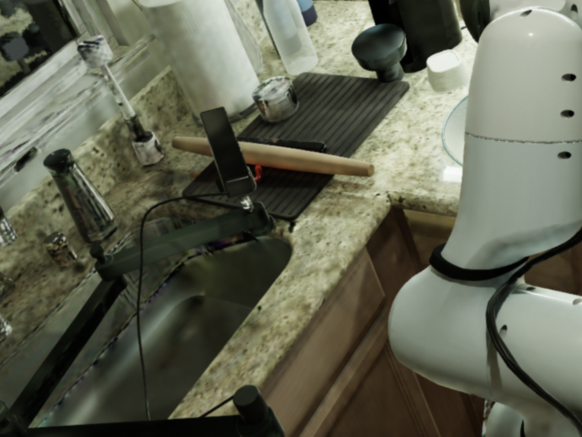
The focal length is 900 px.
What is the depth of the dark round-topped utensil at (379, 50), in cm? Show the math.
True size: about 11.6 cm
Opposite edges: (379, 24), (379, 81)
Size in the image = 81 - 24 = 57 px
Distance from the camera = focal length * true size / size in the image = 900 * 11.6 / 57 = 183.2 cm
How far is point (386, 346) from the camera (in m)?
1.681
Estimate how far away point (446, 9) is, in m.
1.851
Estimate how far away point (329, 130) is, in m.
1.768
